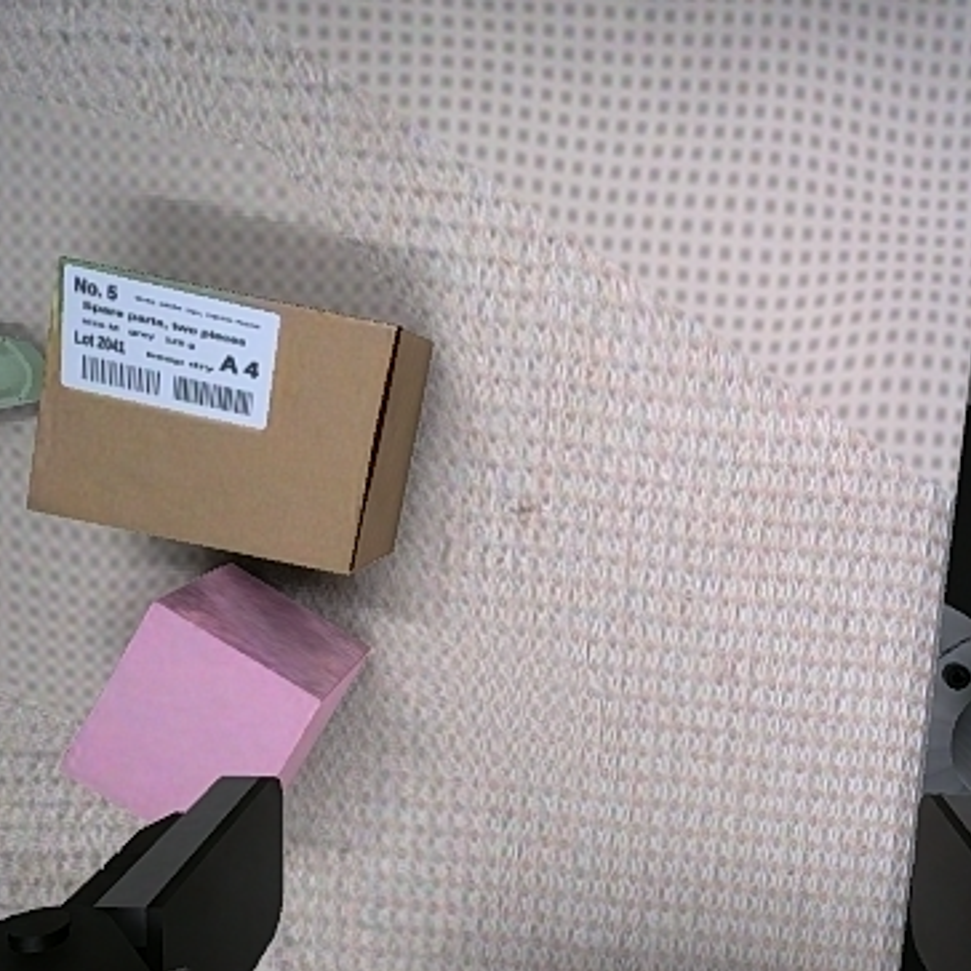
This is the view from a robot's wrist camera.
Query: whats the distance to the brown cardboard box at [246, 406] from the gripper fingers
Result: 0.269m
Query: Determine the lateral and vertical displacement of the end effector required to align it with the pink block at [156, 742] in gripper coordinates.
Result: Left: 0.160m, down: 0.065m
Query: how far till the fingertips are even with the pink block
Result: 0.219m
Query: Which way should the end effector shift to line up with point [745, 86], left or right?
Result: Right
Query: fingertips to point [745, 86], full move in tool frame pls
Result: Right: 0.054m, up: 0.177m, forward: 0.297m
